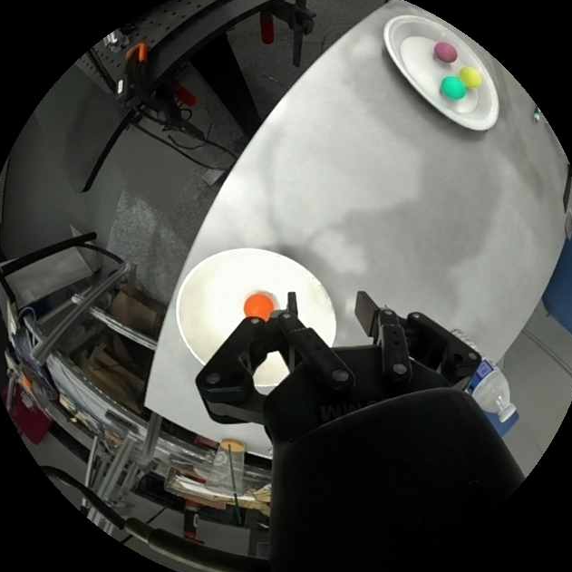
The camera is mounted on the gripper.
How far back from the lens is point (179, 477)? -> 48.1 cm
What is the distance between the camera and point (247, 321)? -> 11.7 cm
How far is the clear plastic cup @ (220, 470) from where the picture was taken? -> 34.9 cm
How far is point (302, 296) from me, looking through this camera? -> 26.4 cm
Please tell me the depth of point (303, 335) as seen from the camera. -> 9.7 cm
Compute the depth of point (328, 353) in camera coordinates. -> 8.4 cm
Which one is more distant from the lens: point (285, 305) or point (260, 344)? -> point (285, 305)
